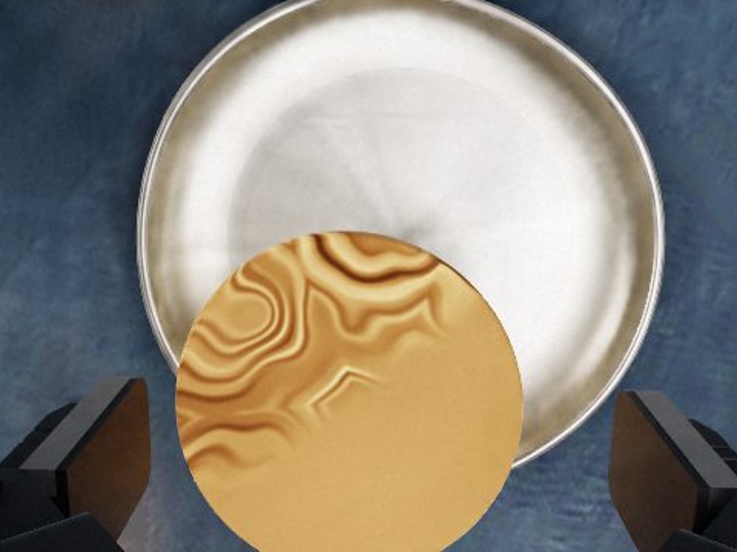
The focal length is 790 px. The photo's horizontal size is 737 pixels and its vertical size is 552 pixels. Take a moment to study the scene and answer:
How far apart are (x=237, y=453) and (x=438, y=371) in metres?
0.049

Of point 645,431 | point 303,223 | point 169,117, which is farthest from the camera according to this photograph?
point 303,223

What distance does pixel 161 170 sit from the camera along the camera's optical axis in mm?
204

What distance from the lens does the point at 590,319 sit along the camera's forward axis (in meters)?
0.219

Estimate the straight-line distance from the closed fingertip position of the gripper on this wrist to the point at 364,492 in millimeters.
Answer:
32

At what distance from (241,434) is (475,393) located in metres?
0.054

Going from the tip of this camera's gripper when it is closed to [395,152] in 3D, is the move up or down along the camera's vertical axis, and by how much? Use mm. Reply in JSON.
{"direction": "up", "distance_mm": 60}

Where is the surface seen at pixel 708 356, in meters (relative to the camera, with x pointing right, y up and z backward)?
(0.097, -0.023, -0.225)

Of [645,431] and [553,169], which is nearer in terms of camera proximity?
[645,431]

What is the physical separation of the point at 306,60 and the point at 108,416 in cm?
11.4

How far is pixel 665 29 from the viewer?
0.667ft

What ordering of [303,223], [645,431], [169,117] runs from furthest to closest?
1. [303,223]
2. [169,117]
3. [645,431]

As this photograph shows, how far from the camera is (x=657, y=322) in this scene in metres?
0.222

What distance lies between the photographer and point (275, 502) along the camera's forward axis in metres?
0.172

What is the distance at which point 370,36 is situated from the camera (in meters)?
0.201

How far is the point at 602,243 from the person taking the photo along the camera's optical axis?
21.4cm

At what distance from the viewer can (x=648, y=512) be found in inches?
4.91

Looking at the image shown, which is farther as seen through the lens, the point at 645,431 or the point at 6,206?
the point at 6,206

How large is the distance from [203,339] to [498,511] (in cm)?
11.3

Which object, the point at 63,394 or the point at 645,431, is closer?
the point at 645,431

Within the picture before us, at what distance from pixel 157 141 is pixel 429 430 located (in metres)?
0.097

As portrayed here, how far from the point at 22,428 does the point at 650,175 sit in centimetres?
18.9

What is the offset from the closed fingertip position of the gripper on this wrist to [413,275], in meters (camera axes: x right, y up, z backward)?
(0.008, 0.027, -0.033)

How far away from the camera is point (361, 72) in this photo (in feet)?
0.671

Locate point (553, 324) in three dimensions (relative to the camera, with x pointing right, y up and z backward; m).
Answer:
(0.052, -0.014, -0.221)

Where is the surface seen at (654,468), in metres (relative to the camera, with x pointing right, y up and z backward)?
(0.045, -0.030, -0.122)

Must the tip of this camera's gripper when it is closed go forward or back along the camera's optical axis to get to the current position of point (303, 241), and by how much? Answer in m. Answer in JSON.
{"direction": "forward", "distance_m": 0.032}
